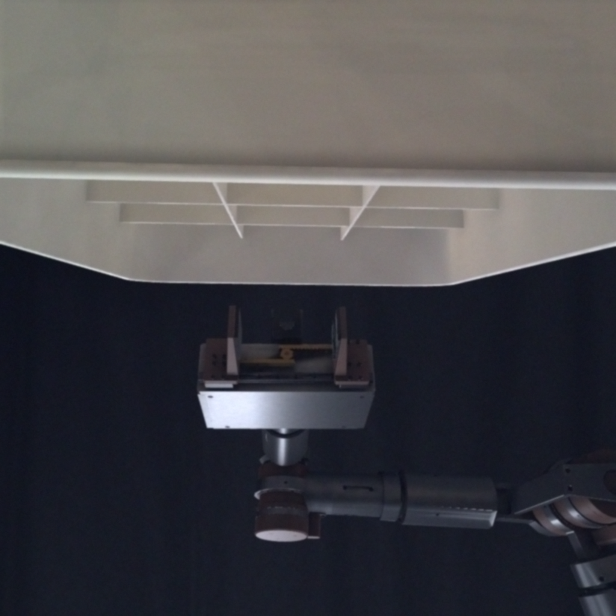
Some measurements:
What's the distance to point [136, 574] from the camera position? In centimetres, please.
141.0 cm
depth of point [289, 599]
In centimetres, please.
141.2 cm
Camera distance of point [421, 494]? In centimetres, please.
67.3 cm
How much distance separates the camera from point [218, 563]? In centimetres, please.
140.5 cm
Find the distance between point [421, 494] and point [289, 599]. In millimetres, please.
883 mm
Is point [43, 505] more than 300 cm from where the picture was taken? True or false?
false
